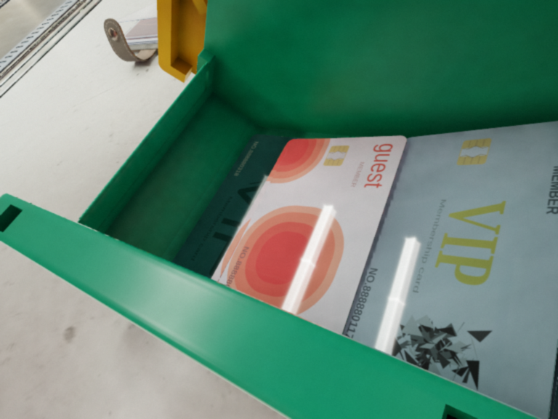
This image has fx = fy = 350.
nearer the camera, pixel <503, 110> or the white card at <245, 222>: pixel <503, 110>
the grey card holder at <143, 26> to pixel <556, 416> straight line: 15.0 inches
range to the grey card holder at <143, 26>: 13.0 inches
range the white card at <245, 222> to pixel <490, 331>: 3.7 inches
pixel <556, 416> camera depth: 3.0 inches
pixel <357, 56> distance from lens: 5.0 inches
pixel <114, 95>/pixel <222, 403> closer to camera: pixel <222, 403>
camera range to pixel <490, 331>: 3.3 inches
